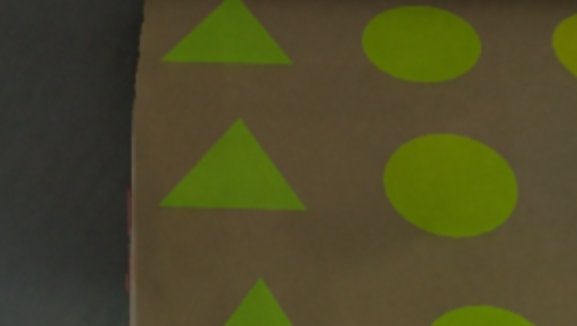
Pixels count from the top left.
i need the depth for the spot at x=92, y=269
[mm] I'd say 187mm.
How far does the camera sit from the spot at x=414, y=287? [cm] 12.3cm, roughly.
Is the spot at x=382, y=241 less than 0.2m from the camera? yes
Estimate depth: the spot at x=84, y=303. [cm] Close to 19.3cm.
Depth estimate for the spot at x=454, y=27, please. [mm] I'd estimate 145mm.
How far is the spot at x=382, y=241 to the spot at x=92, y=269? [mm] Just about 71mm.
